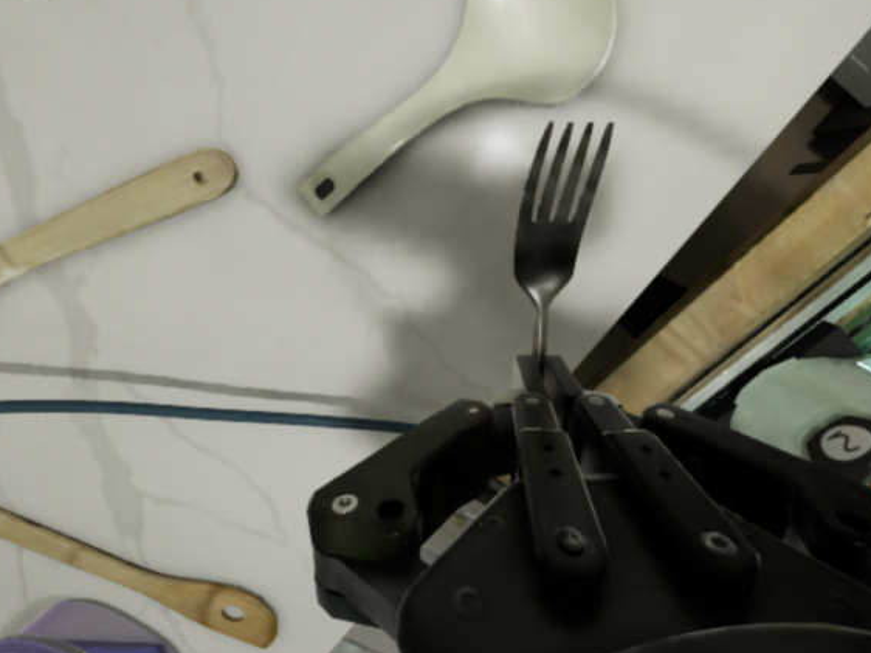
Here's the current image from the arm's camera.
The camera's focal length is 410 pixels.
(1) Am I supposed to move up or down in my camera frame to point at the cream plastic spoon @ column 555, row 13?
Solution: up
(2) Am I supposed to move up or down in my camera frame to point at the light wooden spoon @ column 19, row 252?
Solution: up
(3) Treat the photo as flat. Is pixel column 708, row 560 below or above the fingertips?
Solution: below
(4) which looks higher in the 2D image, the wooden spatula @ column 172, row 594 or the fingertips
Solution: the fingertips
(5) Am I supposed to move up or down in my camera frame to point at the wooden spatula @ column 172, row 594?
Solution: down
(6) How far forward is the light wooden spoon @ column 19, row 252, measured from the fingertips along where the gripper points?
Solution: around 0.108 metres
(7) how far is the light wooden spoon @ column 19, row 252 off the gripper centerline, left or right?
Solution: left 0.310 metres
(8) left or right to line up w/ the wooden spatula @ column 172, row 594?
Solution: left
